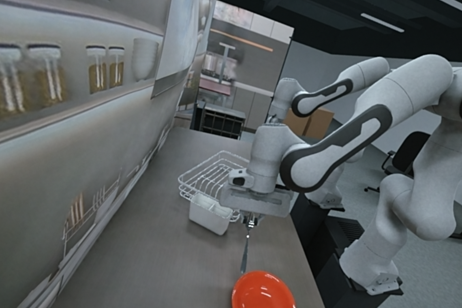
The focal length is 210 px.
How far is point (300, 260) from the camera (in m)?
0.757
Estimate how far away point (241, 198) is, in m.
0.564
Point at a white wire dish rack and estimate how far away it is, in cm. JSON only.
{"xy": [205, 194], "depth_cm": 77.6}
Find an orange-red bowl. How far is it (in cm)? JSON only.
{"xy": [251, 307], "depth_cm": 56.0}
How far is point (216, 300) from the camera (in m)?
0.561
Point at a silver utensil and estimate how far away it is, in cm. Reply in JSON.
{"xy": [244, 264], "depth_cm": 55.5}
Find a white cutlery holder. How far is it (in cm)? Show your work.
Pixel: (203, 206)
Endpoints: (190, 204), (228, 223)
Size in pixels = sqrt((228 - 190)^2 + (223 - 204)^2) = 42 px
True size ≈ 15.4 cm
Depth = focal length * true size / size in pixels = 210 * 15.4 / 42 = 77.0 cm
